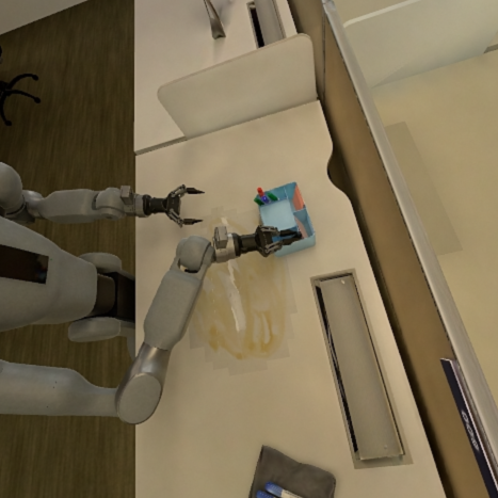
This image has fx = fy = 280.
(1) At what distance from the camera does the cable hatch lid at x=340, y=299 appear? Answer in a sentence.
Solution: The camera is separated from the cable hatch lid at x=340, y=299 by 84.0 centimeters.
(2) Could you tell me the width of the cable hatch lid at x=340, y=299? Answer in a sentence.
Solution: The cable hatch lid at x=340, y=299 has a width of 10.4 centimeters.
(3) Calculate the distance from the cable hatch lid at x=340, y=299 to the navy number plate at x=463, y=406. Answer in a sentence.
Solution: Going straight from the cable hatch lid at x=340, y=299 to the navy number plate at x=463, y=406 covers 40.0 centimeters.
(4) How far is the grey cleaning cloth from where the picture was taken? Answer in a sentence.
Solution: Seen from the camera, the grey cleaning cloth lies at a depth of 73.1 centimeters.
